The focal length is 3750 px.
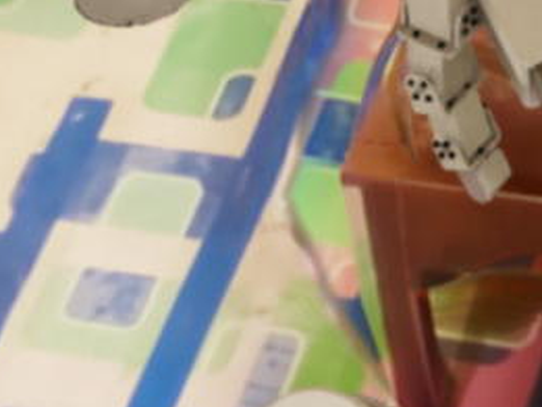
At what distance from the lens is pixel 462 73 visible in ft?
6.391

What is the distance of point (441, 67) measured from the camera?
6.316ft

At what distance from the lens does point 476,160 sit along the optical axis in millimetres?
1968

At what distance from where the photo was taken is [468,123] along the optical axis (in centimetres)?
196.0

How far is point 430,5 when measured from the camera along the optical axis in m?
1.903

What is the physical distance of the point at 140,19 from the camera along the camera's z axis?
2.207 m

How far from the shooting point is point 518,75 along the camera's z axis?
1.882 m
